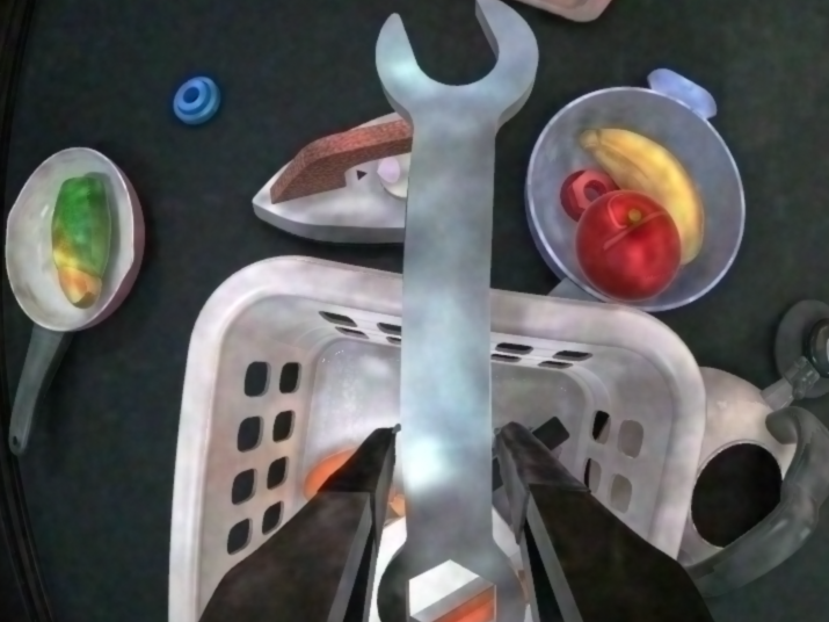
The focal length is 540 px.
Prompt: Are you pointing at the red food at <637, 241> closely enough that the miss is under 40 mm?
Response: No

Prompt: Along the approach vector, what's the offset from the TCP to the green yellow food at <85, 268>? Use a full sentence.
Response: Only counting the approach direction, the green yellow food at <85, 268> is forward of the fingertip plane by 14.7 cm.

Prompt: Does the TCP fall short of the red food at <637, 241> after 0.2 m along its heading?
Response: No

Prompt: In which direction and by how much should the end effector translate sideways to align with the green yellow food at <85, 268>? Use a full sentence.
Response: The off-center distance of the green yellow food at <85, 268> from the gripper centerline is 22.1 cm left.

